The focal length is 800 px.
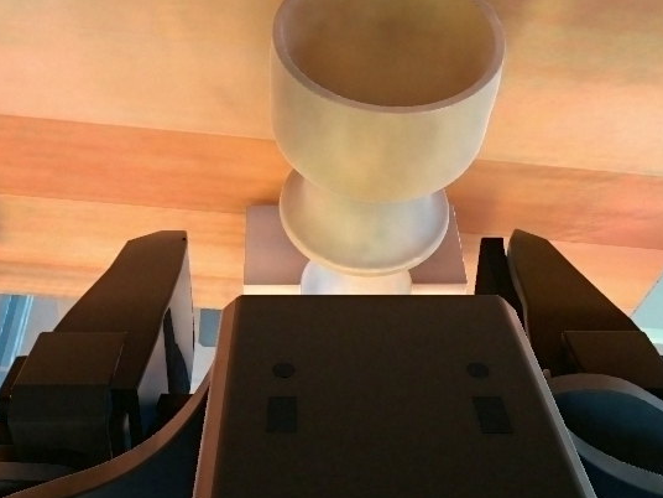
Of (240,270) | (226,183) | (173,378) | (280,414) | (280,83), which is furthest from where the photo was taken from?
(240,270)

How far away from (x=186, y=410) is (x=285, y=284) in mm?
132

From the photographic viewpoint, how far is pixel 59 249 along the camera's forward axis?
24.5 cm

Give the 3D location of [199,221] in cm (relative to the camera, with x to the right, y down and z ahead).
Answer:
(-3.9, -0.8, 23.7)

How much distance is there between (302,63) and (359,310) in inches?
4.25

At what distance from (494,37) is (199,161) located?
0.300ft

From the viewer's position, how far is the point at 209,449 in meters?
0.060

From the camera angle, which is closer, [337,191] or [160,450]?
[160,450]

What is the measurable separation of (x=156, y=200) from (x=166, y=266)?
0.345 ft

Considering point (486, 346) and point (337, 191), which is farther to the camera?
point (337, 191)

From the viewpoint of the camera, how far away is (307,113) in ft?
0.502

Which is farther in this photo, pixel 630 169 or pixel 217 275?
pixel 217 275

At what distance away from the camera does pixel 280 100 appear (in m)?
0.159

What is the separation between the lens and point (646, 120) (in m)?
0.214

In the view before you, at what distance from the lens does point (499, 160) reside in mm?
223

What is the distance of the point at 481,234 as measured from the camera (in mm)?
247

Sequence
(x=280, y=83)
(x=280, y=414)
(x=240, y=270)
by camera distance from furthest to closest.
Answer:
1. (x=240, y=270)
2. (x=280, y=83)
3. (x=280, y=414)

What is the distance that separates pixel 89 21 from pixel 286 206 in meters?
0.063

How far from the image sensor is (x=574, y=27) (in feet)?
0.626

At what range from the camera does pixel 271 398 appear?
0.209 feet

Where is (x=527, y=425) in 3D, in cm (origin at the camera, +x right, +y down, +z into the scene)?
(1.5, 1.3, 6.2)

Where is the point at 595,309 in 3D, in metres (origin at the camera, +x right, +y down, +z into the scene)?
(0.039, 0.009, 0.122)
